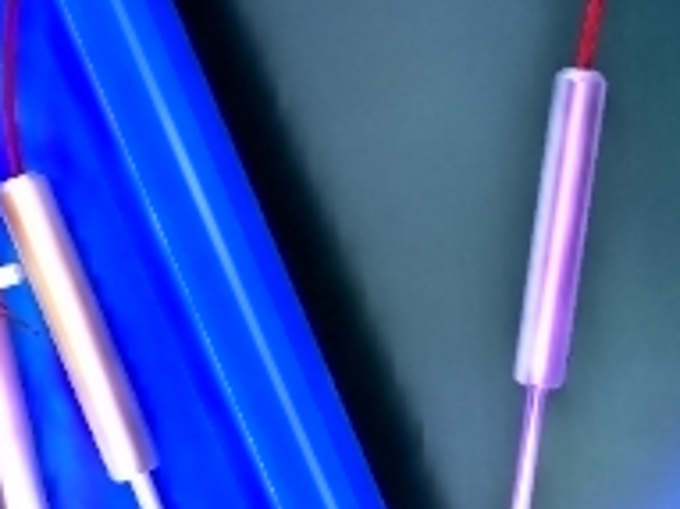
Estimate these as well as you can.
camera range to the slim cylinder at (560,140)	15.9 centimetres
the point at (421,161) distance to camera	16.8 centimetres
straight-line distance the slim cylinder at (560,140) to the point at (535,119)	0.7 centimetres
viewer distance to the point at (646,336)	16.8 centimetres
